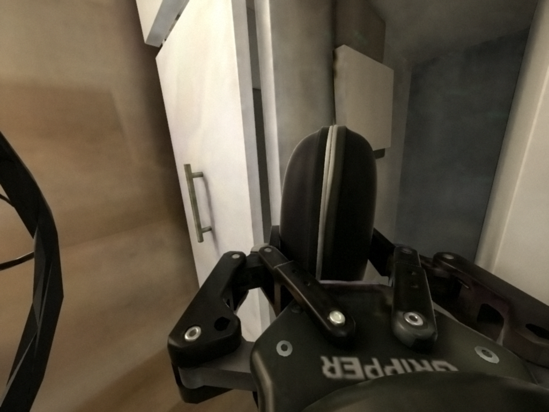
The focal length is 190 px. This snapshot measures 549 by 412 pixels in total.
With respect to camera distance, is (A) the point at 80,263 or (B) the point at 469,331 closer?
(B) the point at 469,331

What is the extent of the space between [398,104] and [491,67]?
0.160m

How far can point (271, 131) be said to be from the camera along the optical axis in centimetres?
21.4

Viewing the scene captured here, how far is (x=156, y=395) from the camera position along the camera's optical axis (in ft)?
1.894

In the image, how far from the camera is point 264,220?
0.585m

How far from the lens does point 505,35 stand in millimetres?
352

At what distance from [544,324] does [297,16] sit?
0.284 metres

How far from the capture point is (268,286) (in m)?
0.118

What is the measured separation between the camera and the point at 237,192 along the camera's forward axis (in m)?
0.246

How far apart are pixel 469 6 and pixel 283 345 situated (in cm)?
47.1

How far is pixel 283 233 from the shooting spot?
0.430 feet

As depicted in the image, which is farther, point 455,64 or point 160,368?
point 160,368

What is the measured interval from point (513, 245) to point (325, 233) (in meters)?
0.097

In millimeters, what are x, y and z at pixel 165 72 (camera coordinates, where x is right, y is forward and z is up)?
(-189, 334, 233)

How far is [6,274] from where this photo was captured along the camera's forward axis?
0.354m

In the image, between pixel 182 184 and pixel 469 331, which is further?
pixel 182 184

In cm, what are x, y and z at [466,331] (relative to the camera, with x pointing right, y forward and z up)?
(6.6, 6.6, -4.3)
